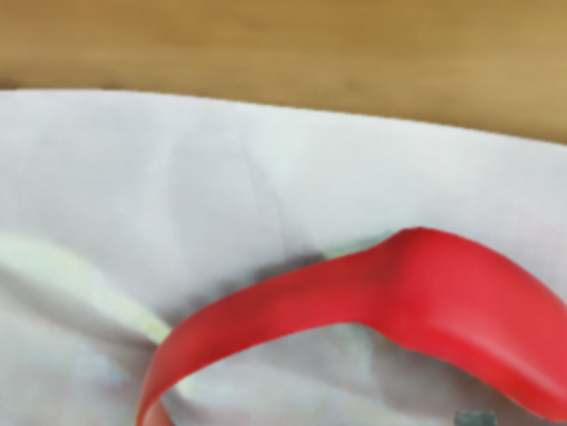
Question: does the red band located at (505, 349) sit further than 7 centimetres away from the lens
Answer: yes

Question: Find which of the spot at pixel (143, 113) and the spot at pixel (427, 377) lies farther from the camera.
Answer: the spot at pixel (427, 377)

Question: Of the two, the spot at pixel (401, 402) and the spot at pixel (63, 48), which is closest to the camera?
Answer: the spot at pixel (63, 48)

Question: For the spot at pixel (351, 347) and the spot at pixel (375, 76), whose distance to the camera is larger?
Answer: the spot at pixel (351, 347)

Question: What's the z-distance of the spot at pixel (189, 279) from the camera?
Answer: 16.4 centimetres

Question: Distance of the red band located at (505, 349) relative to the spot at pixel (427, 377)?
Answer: 3.8 centimetres

